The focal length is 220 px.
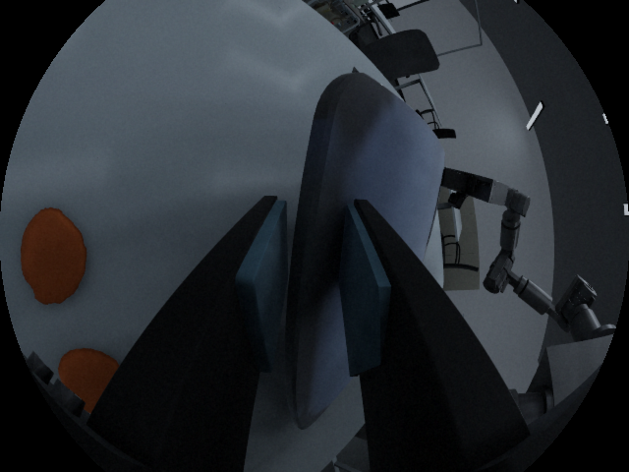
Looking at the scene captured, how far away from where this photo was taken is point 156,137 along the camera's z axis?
0.097 metres

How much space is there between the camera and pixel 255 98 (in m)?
0.157

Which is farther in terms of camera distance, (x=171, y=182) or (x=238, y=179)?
(x=238, y=179)

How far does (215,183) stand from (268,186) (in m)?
0.045

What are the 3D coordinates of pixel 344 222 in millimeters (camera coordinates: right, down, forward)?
(9, -4, 66)

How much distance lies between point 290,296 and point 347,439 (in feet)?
1.020

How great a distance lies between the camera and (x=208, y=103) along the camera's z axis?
12.4 centimetres

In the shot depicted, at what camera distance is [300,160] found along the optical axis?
0.193m

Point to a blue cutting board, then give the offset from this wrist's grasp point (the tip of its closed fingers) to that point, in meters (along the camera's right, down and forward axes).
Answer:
[361,163], offset (0.015, -0.025, -0.006)

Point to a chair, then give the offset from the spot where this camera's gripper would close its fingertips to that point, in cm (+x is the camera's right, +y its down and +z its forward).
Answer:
(411, 58), offset (76.7, -140.7, 112.2)

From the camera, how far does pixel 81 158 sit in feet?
0.202

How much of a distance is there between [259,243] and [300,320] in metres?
0.035

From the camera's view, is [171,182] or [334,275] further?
[171,182]

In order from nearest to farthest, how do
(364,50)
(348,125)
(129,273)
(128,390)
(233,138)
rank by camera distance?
(128,390)
(348,125)
(129,273)
(233,138)
(364,50)

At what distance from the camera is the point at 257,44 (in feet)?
0.525

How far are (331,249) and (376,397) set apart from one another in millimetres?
43

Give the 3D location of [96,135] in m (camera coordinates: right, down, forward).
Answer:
(-0.121, -0.056, 0.067)

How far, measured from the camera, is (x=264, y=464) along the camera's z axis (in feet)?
0.378

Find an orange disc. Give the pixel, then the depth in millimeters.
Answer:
(74, 253), 57 millimeters

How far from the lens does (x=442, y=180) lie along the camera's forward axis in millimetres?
322
